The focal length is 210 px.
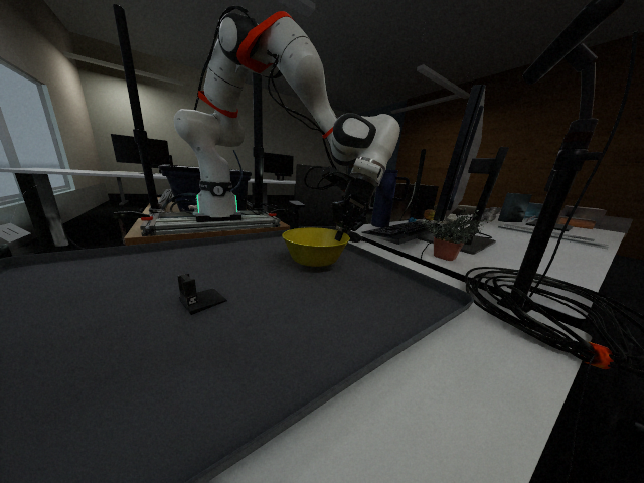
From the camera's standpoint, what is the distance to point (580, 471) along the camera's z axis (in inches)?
30.50

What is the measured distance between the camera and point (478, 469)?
0.609 feet

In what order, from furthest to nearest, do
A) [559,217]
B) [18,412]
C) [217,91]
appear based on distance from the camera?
[559,217], [217,91], [18,412]

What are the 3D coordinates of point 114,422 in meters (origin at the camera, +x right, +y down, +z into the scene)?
(-0.198, 0.172, 0.198)

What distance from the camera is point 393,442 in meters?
0.201

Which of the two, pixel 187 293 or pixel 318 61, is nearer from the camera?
pixel 187 293

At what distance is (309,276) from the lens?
0.511 metres

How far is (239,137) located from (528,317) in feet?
3.388

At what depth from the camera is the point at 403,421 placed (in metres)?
0.219

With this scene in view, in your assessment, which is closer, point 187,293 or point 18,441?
point 18,441

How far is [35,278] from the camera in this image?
42.1 cm

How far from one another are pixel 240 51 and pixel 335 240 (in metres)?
0.566

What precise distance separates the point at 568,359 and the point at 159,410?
1.792 feet

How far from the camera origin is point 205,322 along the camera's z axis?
1.096 feet

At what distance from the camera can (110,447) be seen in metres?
0.181

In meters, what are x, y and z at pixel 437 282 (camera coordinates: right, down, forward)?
(0.267, 0.094, 0.483)

